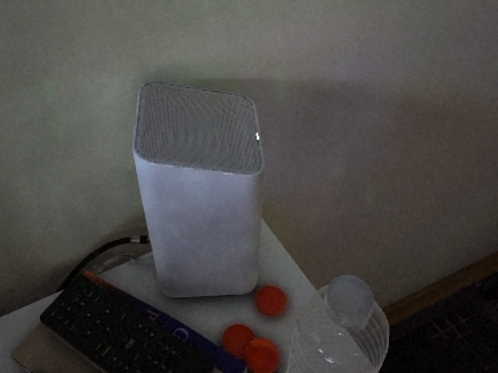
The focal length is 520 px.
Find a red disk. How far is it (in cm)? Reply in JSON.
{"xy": [266, 349], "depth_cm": 49.0}
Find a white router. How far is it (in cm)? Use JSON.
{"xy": [217, 219], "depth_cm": 44.0}
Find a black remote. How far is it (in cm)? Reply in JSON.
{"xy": [109, 333], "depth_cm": 45.9}
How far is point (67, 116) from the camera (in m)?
0.47
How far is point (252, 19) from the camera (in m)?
0.49
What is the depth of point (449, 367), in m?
1.10
